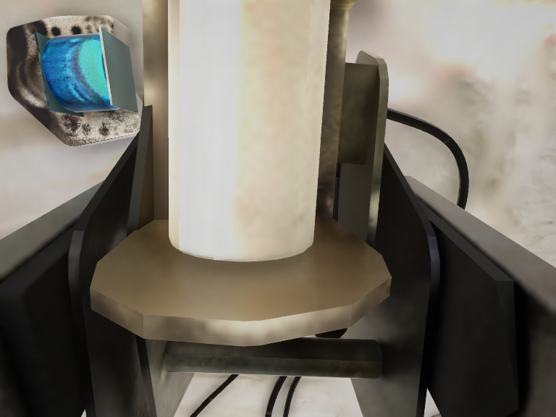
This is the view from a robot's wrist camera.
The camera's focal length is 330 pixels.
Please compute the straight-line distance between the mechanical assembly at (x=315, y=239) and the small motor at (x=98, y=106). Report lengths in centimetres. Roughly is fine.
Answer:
approx 16 cm
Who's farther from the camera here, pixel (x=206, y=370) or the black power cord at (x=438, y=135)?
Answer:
The black power cord at (x=438, y=135).
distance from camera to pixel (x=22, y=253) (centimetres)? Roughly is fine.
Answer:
I'd say 4 cm.
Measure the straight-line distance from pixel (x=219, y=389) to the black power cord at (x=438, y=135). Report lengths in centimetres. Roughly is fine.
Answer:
About 22 cm.
